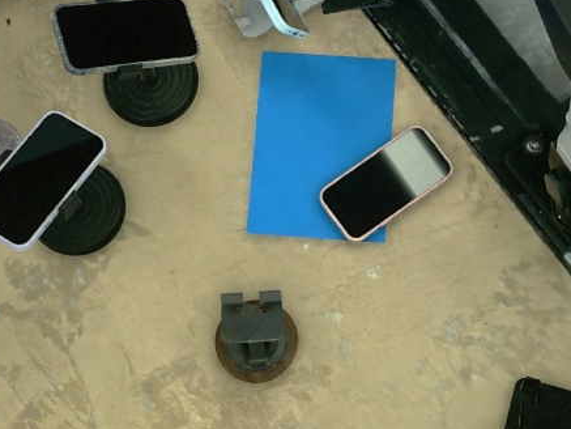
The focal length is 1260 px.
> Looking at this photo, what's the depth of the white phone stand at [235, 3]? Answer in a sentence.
From the viewpoint of this photo, the white phone stand at [235, 3] is 147 cm away.
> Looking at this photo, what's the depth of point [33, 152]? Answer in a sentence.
From the viewpoint of this photo, point [33, 152] is 126 cm away.
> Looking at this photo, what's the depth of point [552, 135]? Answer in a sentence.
From the viewpoint of this photo, point [552, 135] is 144 cm away.
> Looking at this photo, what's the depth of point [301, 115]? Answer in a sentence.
From the viewpoint of this photo, point [301, 115] is 149 cm away.
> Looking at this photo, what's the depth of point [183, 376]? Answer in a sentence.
From the viewpoint of this photo, point [183, 376] is 143 cm away.
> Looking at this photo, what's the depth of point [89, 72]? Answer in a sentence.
From the viewpoint of this photo, point [89, 72] is 126 cm away.
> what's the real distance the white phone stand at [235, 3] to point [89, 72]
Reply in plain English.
Straight-line distance, the white phone stand at [235, 3] to point [89, 72]: 27 cm.
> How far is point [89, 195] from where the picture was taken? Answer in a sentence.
Point [89, 195] appears at a camera distance of 146 cm.
